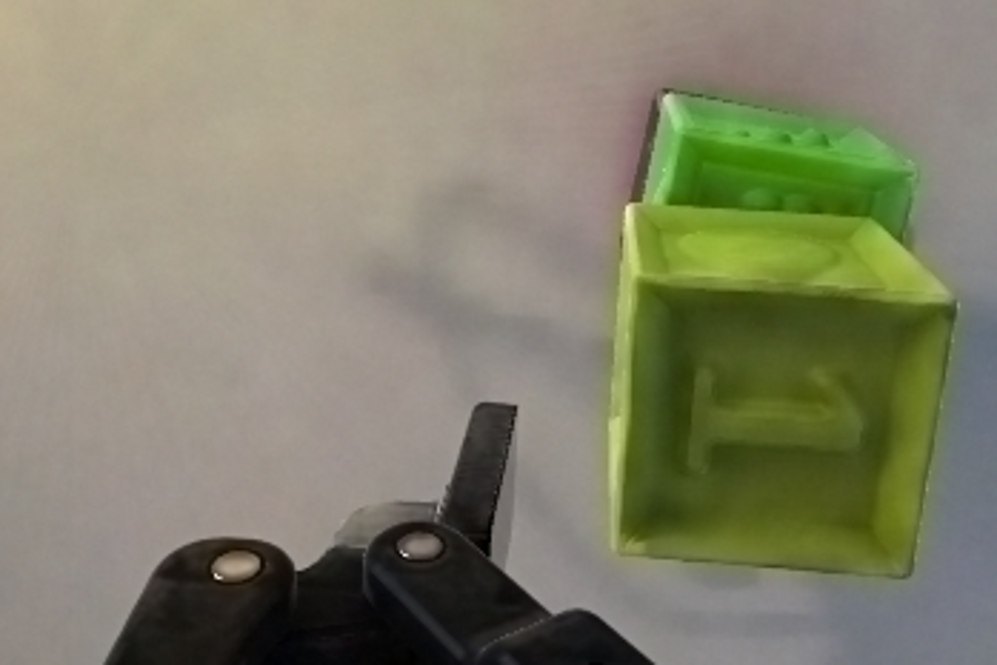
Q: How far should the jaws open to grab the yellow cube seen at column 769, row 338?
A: about 2.2 in
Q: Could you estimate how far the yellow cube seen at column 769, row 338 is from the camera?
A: about 6.8 in
